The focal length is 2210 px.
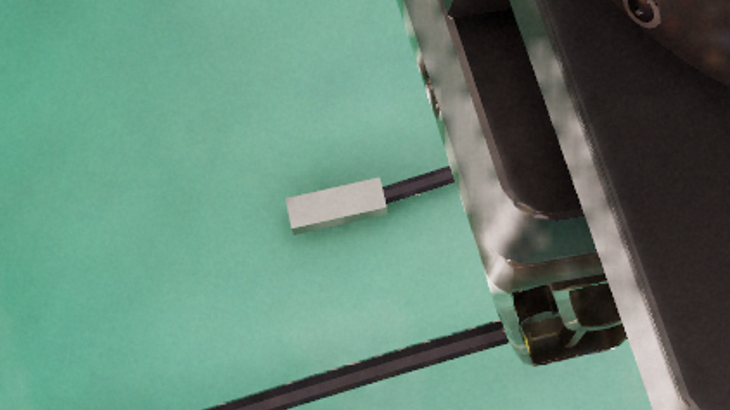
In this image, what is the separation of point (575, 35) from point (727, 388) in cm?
3.2

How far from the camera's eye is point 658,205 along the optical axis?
0.173m

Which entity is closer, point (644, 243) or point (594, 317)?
point (644, 243)

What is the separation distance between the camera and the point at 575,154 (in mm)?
177

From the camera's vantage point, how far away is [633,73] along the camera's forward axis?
178 millimetres

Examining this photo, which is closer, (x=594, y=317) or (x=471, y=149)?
(x=471, y=149)

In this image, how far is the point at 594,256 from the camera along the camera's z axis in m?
0.203

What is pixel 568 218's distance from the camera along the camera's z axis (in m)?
0.192

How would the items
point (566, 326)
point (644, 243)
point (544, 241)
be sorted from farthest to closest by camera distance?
point (566, 326)
point (544, 241)
point (644, 243)

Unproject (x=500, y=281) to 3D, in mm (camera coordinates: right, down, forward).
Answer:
(12, 7, 203)

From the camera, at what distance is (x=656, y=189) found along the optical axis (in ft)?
0.569

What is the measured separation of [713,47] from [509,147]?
24 millimetres

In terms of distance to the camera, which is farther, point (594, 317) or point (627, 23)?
point (594, 317)

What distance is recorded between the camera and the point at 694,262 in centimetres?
17.1

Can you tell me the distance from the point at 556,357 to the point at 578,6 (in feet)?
0.335

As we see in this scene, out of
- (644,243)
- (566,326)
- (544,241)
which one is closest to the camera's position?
(644,243)

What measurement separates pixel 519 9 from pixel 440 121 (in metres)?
0.029

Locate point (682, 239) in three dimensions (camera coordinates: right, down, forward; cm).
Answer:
(2.4, 0.3, 17.2)

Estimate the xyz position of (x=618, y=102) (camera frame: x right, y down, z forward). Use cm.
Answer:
(2.0, -0.8, 17.7)

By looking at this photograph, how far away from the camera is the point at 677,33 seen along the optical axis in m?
0.177

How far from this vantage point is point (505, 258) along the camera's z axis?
19.8 cm

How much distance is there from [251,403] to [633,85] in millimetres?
111
